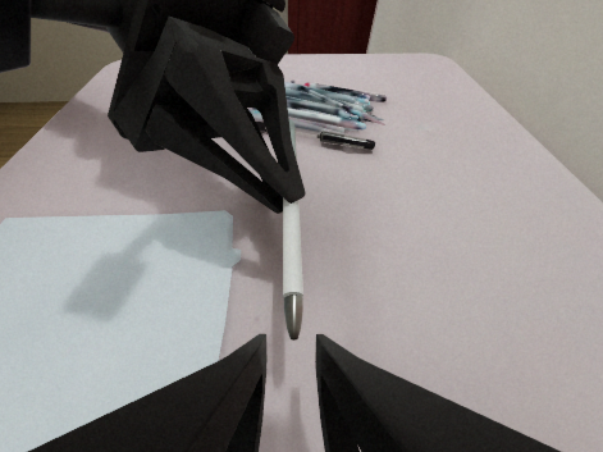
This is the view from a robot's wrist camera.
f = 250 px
In camera coordinates, the pen barrel @ <291, 222> has a depth of 0.121 m.
Between point <72, 186> and point <360, 425>, the lens is nearest to point <360, 425>.
Ranking point <68, 1> and point <467, 141> by depth, the farther comes out as point <467, 141>.
As the crow flies, the pen barrel @ <291, 222> to point <467, 141> is 0.283 m.
Point <551, 14> lies at roughly 0.299 m from the camera.
The camera sees point <505, 129> at a depth of 0.316 m.
